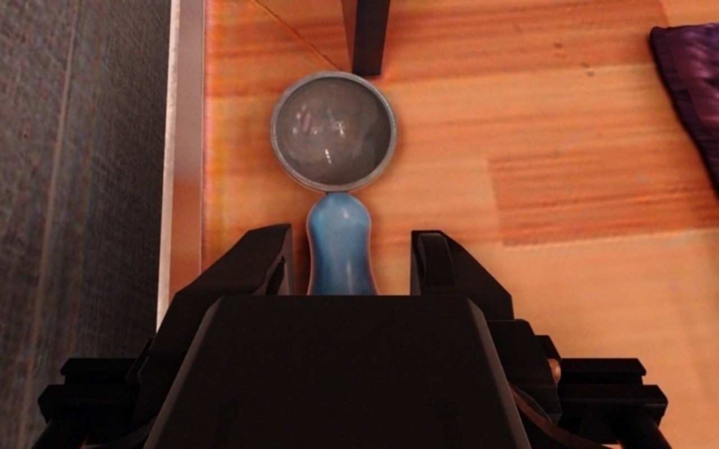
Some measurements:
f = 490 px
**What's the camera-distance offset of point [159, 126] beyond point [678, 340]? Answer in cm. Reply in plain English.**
Just about 16.4 centimetres.

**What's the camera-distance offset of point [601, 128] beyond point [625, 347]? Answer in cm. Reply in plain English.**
Just about 2.3 centimetres.

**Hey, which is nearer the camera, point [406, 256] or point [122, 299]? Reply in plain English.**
The closer one is point [406, 256].

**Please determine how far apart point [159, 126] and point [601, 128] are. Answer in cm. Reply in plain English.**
I get 25.0 centimetres.

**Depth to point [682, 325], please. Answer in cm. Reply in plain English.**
The depth is 14.0 centimetres.

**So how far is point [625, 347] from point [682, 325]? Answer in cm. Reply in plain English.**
About 1.8 centimetres, straight-line.

